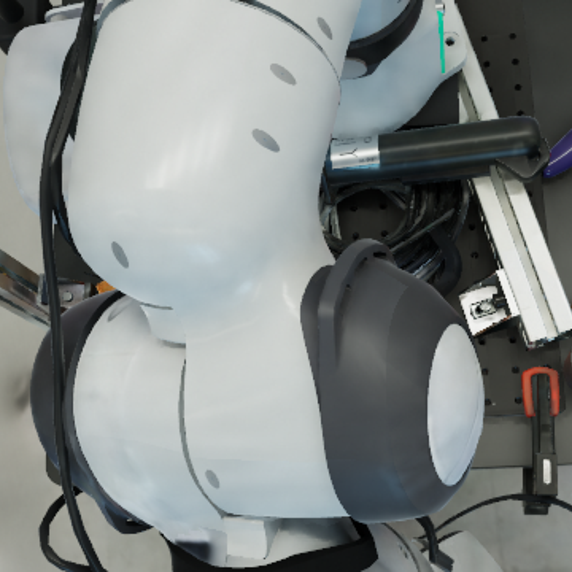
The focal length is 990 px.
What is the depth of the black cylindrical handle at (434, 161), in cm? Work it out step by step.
True size ≈ 4.5 cm
Edge pixels: (431, 127), (437, 182)
Size in the image = √((437 - 431)² + (182 - 127)²) = 55 px
Depth = focal length × true size / size in the image = 990 × 4.5 / 55 = 81.0 cm
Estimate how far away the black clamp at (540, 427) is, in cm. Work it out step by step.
True size ≈ 10.6 cm
Edge pixels: (540, 367), (540, 495)
Size in the image = 495 - 367 = 128 px
Depth = focal length × true size / size in the image = 990 × 10.6 / 128 = 82.0 cm
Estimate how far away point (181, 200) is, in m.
0.370
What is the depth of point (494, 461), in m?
0.814
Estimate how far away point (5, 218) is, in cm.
170.2
